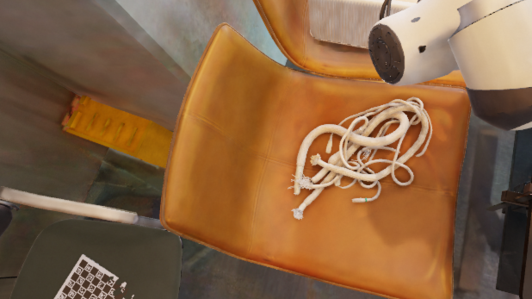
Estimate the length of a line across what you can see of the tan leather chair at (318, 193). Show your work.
Actual span ≈ 43.1 cm
Opposite edges: (297, 274), (350, 78)
Apparent span = √((350 − 297)² + (274 − 78)²) = 203 px
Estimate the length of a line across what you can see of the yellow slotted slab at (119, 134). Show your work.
Actual span ≈ 14.0 cm
Opposite edges: (114, 149), (128, 112)
Apparent span = √((128 − 114)² + (149 − 112)²) = 40 px
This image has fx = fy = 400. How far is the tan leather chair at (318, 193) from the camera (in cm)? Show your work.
Depth = focal length × actual span / apparent span = 400 × 43.1 / 203 = 84.9 cm
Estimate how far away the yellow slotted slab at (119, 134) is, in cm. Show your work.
Depth = focal length × actual span / apparent span = 400 × 14.0 / 40 = 140.0 cm
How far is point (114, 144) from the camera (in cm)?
141.9
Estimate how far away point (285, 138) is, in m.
0.88
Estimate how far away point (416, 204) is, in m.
0.82
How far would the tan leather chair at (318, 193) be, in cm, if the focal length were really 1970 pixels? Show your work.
Depth = focal length × actual span / apparent span = 1970 × 43.1 / 203 = 418.3 cm
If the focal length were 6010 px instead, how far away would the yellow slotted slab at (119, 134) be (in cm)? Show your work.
Depth = focal length × actual span / apparent span = 6010 × 14.0 / 40 = 2103.5 cm
